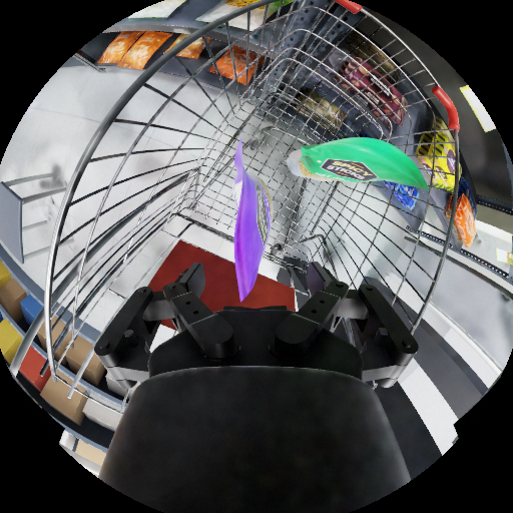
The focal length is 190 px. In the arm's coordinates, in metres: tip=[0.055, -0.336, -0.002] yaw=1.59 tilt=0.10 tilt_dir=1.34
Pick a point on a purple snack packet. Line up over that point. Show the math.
Purple snack packet: pixel (244, 189)
Where the gripper would land: (249, 241)
Offset right in the picture ≈ -0.005 m
Offset up in the picture ≈ 0.063 m
Picture right, in the arm's axes = (cos(yaw), sin(yaw)) = (cos(1.59), sin(1.59)) = (-0.019, 1.000)
Picture up, in the arm's axes = (-sin(yaw), cos(yaw)) = (-1.000, -0.019)
Move = offset right × picture right + offset up × picture up = -0.005 × (-0.019, 1.000) + 0.063 × (-1.000, -0.019) = (-0.063, -0.006) m
Target = tip + move = (0.055, -0.336) + (-0.063, -0.006) = (-0.008, -0.342) m
Length of the move = √((-0.063)² + (-0.006)²) = 0.063 m
Lined up to begin with (within 0.02 m)? 0.063 ≥ 0.02, so no
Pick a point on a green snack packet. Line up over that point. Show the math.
Green snack packet: pixel (356, 165)
Where the gripper would land: (249, 241)
Offset right in the picture ≈ 0.150 m
Offset up in the picture ≈ 0.105 m
Picture right, in the arm's axes = (cos(yaw), sin(yaw)) = (cos(1.59), sin(1.59)) = (-0.019, 1.000)
Picture up, in the arm's axes = (-sin(yaw), cos(yaw)) = (-1.000, -0.019)
Move = offset right × picture right + offset up × picture up = 0.150 × (-0.019, 1.000) + 0.105 × (-1.000, -0.019) = (-0.108, 0.148) m
Target = tip + move = (0.055, -0.336) + (-0.108, 0.148) = (-0.053, -0.188) m
Length of the move = √((-0.108)² + 0.148²) = 0.183 m
Lined up to begin with (within 0.02 m)? 0.183 ≥ 0.02, so no
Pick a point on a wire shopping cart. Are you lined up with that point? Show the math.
Wire shopping cart: pixel (182, 259)
Where the gripper would land: (249, 241)
Offset right in the picture ≈ -0.115 m
Offset up in the picture ≈ -0.052 m
Picture right, in the arm's axes = (cos(yaw), sin(yaw)) = (cos(1.59), sin(1.59)) = (-0.019, 1.000)
Picture up, in the arm's axes = (-sin(yaw), cos(yaw)) = (-1.000, -0.019)
Move = offset right × picture right + offset up × picture up = -0.115 × (-0.019, 1.000) + (-0.052) × (-1.000, -0.019) = (0.054, -0.114) m
Target = tip + move = (0.055, -0.336) + (0.054, -0.114) = (0.109, -0.450) m
Length of the move = √(0.054² + (-0.114)²) = 0.126 m
Lined up (within 0.02 m)? 0.126 ≥ 0.02, so no
